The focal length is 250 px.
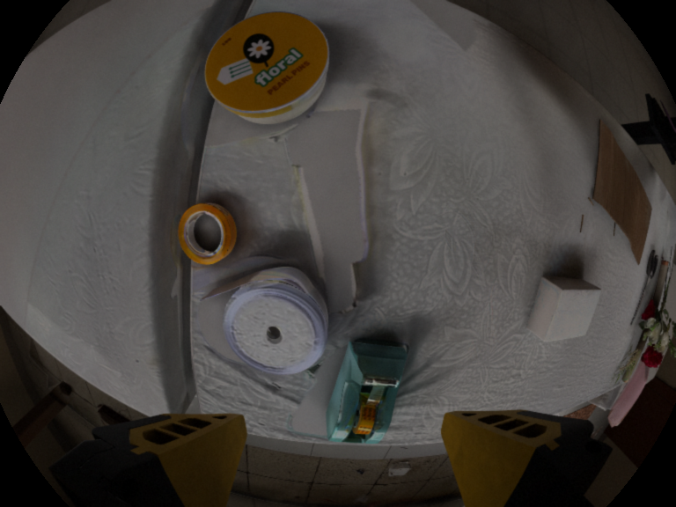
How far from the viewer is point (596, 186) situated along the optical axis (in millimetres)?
191

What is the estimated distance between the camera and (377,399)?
0.618 ft

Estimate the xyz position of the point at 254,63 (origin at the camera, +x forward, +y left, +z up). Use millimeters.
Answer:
(132, 56, 128)

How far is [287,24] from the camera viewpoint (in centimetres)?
12.6

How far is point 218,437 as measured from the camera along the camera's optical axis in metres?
0.07

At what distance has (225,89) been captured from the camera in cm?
13.5

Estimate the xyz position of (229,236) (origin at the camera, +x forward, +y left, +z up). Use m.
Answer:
(0.180, 0.082, 0.013)

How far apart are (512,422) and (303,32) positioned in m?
0.24

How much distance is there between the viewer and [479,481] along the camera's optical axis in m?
0.06

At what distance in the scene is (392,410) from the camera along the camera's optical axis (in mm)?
193

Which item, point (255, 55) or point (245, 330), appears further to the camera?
point (245, 330)

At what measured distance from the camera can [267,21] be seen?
0.12 m

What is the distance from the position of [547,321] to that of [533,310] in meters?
0.02

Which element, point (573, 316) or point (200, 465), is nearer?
point (200, 465)

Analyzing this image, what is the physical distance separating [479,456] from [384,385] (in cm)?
12.5

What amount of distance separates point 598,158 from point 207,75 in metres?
0.43

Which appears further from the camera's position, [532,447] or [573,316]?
[573,316]
